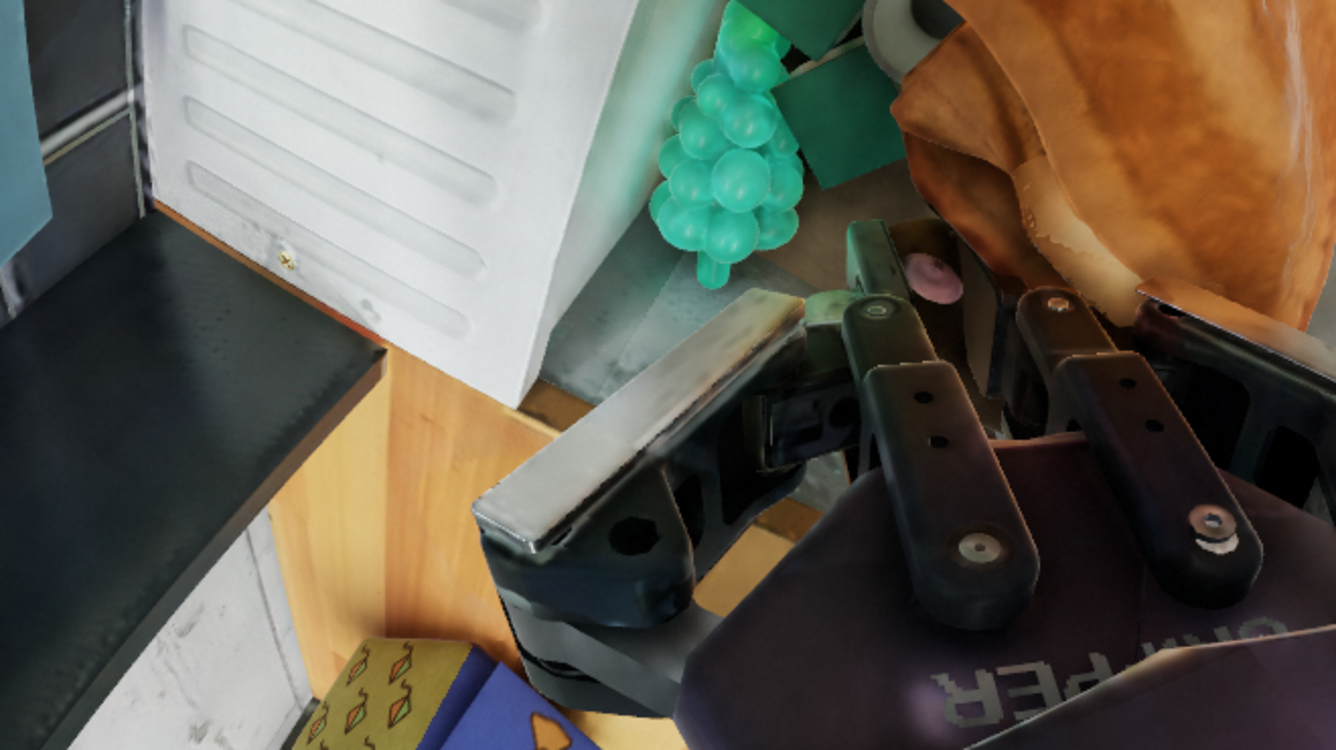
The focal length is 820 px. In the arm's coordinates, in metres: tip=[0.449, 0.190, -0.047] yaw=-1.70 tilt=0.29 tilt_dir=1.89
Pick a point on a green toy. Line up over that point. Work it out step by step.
Green toy: at (722, 155)
Spot straight below the gripper: (918, 234)
Error right in the picture ≈ -0.051 m
Error up in the picture ≈ 0.003 m
Picture right, in the arm's axes = (cos(yaw), sin(yaw)) = (cos(-1.70), sin(-1.70)) = (-0.129, -0.992)
Picture up, in the arm's axes = (-sin(yaw), cos(yaw)) = (0.992, -0.129)
Move = error right × picture right + error up × picture up = -0.051 × (-0.129, -0.992) + 0.003 × (0.992, -0.129) = (0.010, 0.050) m
New position = tip + move = (0.449, 0.190) + (0.010, 0.050) = (0.459, 0.240) m
Length of the move = √(0.010² + 0.050²) = 0.051 m
Lined up already (within 0.02 m)? 0.051 ≥ 0.02, so no
